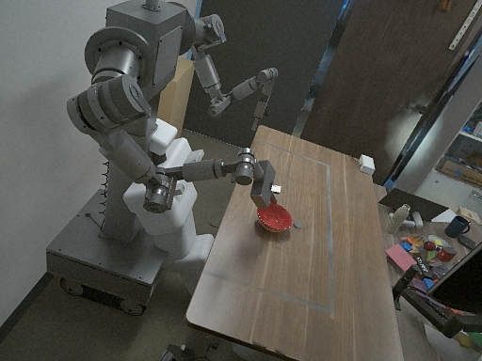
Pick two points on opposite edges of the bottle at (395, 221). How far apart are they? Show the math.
Physical size ≈ 18.3 cm
Opposite edges: (387, 232), (408, 205)
Size in the image = √((408 − 387)² + (232 − 205)²) = 34 px
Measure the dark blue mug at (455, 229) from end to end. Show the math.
Physical size ≈ 13.4 cm
Opposite edges: (450, 237), (465, 219)
Size in the image = √((465 − 450)² + (237 − 219)²) = 23 px
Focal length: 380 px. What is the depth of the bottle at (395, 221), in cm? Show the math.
Distance from the camera = focal length × physical size / size in the image = 380 × 18.3 / 34 = 204.5 cm
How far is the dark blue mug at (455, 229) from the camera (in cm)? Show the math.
Distance from the camera = focal length × physical size / size in the image = 380 × 13.4 / 23 = 221.4 cm
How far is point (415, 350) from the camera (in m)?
1.476
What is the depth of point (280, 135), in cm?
234.3
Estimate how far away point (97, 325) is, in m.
1.982
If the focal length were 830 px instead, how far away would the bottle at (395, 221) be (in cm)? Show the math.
Distance from the camera = focal length × physical size / size in the image = 830 × 18.3 / 34 = 446.7 cm
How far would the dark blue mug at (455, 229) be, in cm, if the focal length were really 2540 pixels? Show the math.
Distance from the camera = focal length × physical size / size in the image = 2540 × 13.4 / 23 = 1479.8 cm
